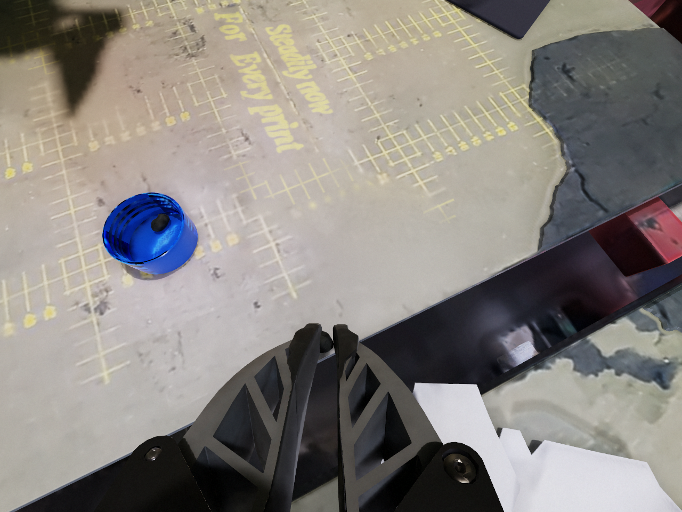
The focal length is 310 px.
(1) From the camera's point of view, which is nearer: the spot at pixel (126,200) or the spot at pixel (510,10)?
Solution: The spot at pixel (126,200).
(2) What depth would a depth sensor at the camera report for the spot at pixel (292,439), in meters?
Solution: 0.077 m.
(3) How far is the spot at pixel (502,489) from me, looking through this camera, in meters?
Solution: 0.135 m.
